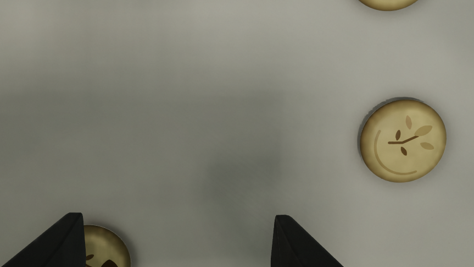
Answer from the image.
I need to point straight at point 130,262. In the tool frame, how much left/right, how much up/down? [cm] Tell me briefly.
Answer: Move 1.6 cm left and 3.9 cm down.
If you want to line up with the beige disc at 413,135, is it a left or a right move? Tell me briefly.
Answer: The beige disc at 413,135? right.
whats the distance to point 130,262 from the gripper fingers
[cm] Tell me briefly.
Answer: The gap is 5.4 cm.
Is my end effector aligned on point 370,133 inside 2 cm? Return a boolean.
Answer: false
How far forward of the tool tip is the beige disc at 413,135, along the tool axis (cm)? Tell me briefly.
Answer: The beige disc at 413,135 is 4.1 cm ahead.
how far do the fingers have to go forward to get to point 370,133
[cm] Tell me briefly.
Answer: Looks like 4.2 cm.
